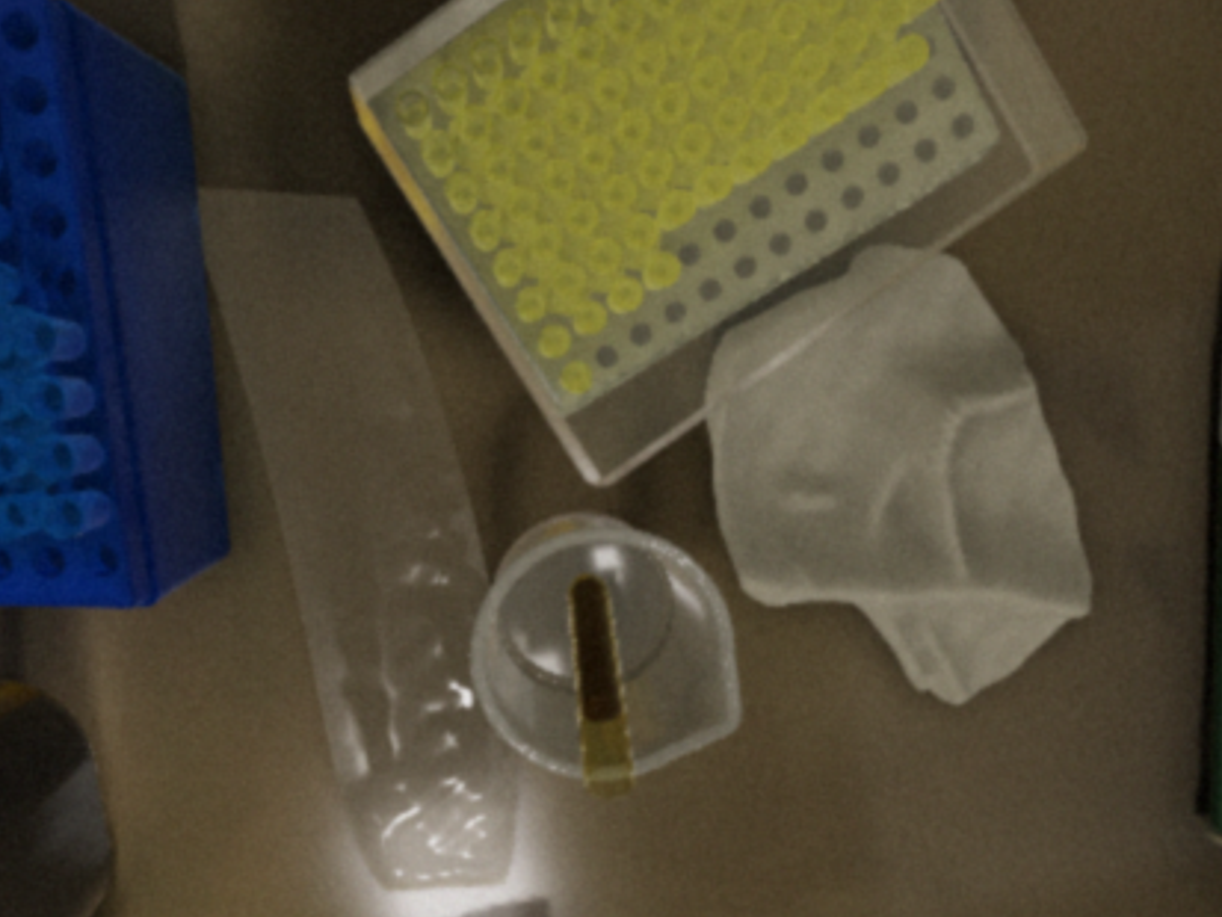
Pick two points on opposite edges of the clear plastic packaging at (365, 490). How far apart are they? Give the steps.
Actual size ≈ 21.4 cm
Edge pixels: (289, 192), (466, 886)
Size in pixels = sqrt((466 - 289)^2 + (886 - 192)^2) = 716 px
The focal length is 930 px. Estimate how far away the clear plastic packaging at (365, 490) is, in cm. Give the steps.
Distance = focal length * actual size / size in pixels = 930 * 21.4 / 716 = 27.8 cm
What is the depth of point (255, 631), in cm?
28.3
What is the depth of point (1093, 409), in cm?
27.1
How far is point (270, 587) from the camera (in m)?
0.280
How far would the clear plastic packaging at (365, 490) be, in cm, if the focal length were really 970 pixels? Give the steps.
Distance = focal length * actual size / size in pixels = 970 * 21.4 / 716 = 29.0 cm
